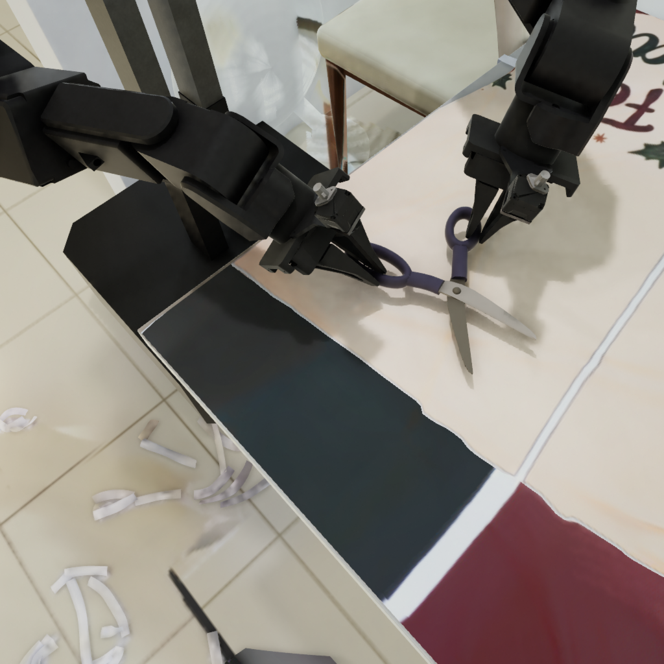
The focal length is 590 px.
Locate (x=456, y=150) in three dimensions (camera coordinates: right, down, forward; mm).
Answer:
(145, -212, 693)

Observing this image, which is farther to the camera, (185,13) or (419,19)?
(419,19)

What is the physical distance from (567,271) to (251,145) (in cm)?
33.5

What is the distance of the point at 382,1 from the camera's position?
4.471 ft

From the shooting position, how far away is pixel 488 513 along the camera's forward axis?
483mm

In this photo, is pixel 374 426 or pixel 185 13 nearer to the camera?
pixel 374 426

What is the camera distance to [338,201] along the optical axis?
0.438 m

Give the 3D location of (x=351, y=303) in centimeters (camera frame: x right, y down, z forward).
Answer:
(2.0, -2.8, 59.7)

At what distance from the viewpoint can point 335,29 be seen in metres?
1.322

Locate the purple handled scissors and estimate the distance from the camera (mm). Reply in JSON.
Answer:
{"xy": [457, 283], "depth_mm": 564}

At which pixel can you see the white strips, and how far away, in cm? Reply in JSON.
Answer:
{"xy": [79, 602], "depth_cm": 121.8}

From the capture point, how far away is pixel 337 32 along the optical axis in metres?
1.316

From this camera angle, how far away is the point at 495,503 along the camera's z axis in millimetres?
486

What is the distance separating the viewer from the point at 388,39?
4.221 feet

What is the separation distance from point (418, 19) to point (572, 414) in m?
1.108

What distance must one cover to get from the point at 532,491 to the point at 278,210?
0.314 meters

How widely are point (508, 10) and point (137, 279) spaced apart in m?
0.912

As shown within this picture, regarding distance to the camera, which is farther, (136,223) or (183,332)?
(136,223)

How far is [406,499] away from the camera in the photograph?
1.621 feet
